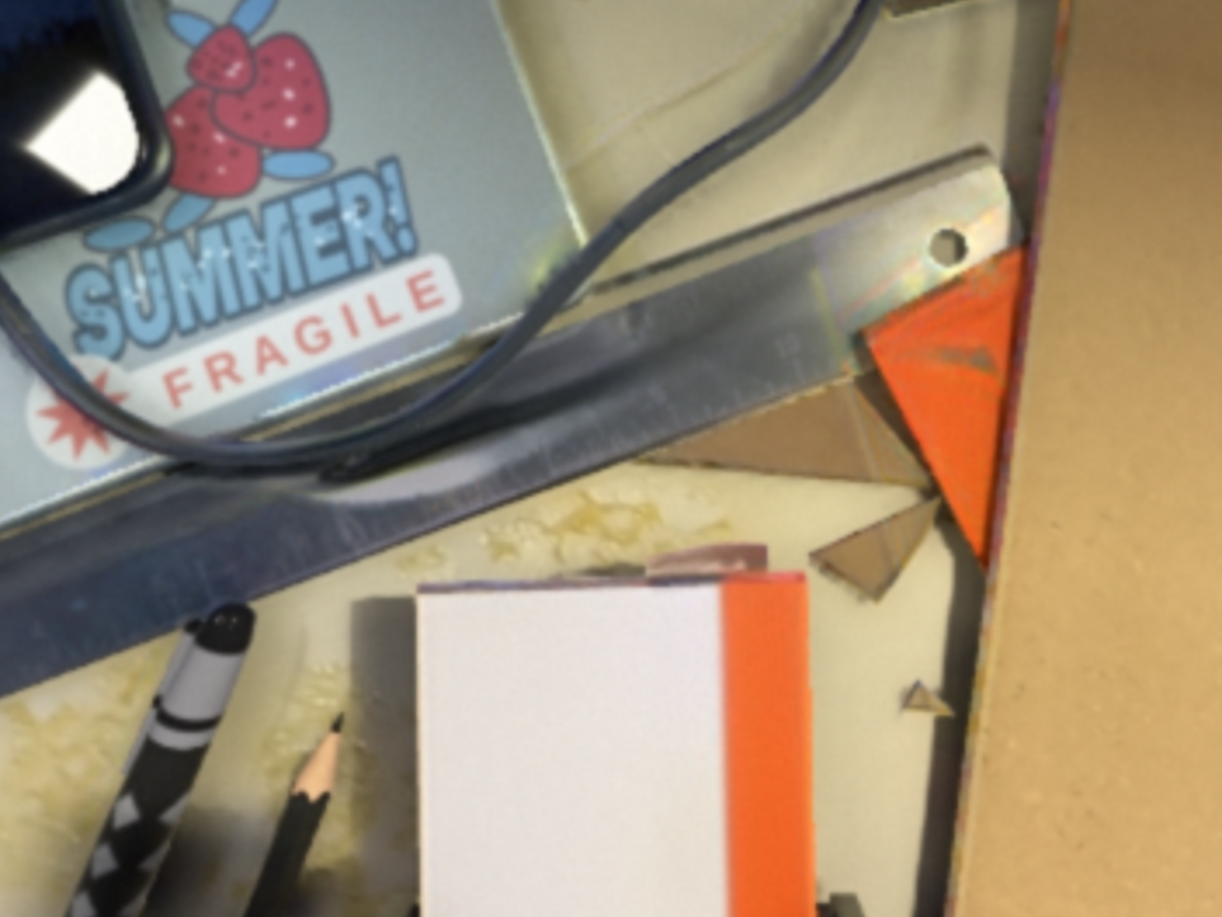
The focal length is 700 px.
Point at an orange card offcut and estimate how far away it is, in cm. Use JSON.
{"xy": [952, 352], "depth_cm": 13.2}
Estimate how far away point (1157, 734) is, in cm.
12.8
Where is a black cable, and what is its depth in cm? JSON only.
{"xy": [466, 383], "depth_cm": 12.1}
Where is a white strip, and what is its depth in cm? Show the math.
Position in the image: (668, 731)
Opposite edges: (420, 817), (812, 812)
Span in pixels = √((812 − 420)² + (817 − 812)²) = 392 px
Real span ≈ 5.8 cm
Distance = focal length × real span ÷ span in pixels = 700 × 5.8 ÷ 392 = 10.4 cm
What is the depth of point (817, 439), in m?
0.14
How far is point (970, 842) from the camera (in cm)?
12.8
